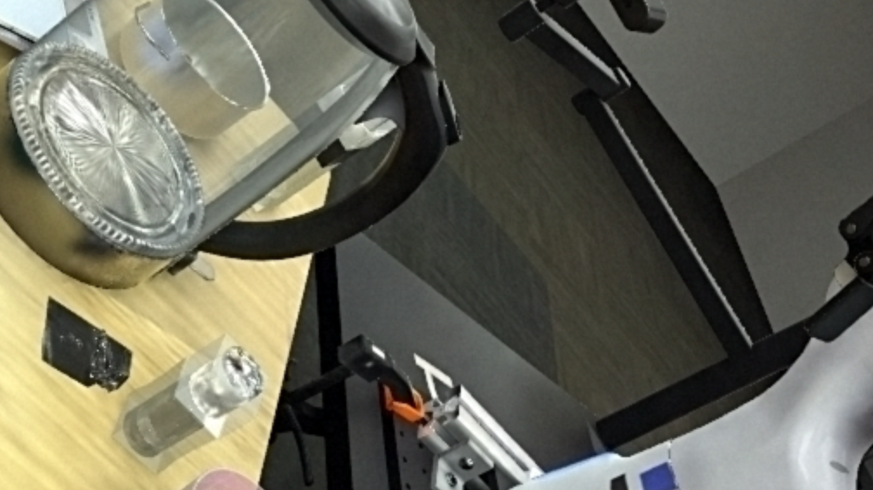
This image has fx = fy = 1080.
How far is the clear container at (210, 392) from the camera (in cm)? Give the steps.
Real size ≈ 8.7 cm
Edges: (124, 446), (257, 365)
Apparent size = sqrt((257 - 124)^2 + (446 - 365)^2) = 156 px
Distance = focal length * real size / apparent size = 1080 * 8.7 / 156 = 60.2 cm
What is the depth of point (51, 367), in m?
0.585
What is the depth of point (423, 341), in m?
1.041
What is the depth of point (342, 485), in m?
0.830
